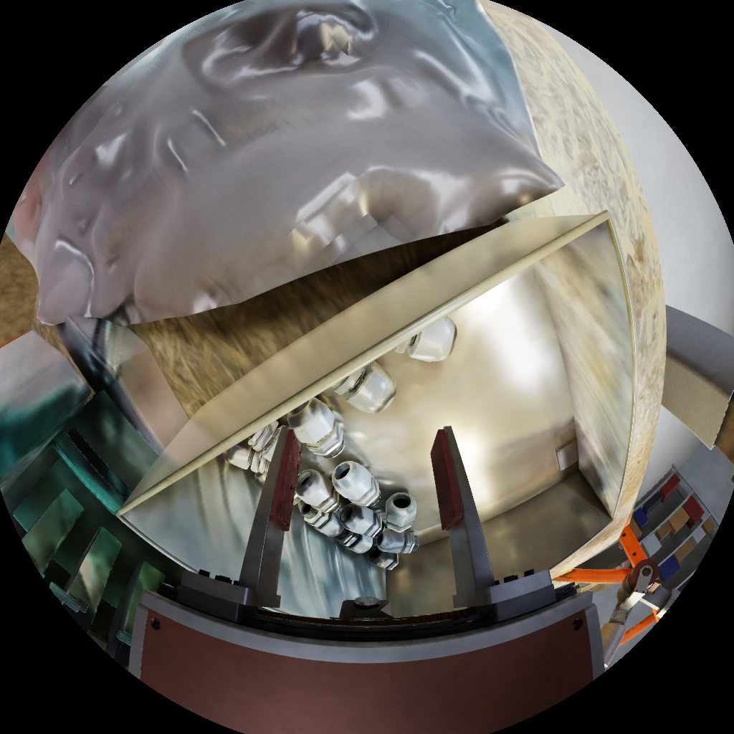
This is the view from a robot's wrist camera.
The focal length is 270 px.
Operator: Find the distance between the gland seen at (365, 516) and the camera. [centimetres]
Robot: Somewhere near 23.3 cm.
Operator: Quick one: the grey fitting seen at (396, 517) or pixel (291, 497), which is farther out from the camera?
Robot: The grey fitting seen at (396, 517) is more distant.
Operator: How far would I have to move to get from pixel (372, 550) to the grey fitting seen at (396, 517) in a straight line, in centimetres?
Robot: That's roughly 12.0 cm.
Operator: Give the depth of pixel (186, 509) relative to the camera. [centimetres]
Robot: 14.2 cm.
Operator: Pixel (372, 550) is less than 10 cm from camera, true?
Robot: No
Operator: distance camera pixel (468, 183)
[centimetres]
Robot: About 8.5 cm.
